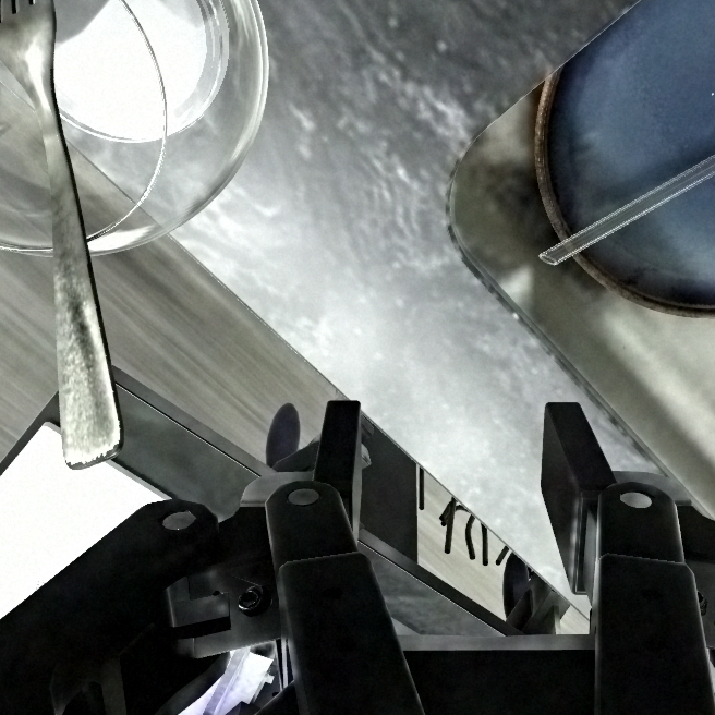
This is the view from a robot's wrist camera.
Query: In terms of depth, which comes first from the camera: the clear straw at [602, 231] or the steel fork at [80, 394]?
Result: the steel fork
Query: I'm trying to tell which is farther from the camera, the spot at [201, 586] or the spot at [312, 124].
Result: the spot at [312, 124]
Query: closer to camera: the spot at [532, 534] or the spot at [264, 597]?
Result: the spot at [264, 597]
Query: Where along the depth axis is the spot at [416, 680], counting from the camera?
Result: 96 millimeters
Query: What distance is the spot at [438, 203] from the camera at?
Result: 322 millimeters
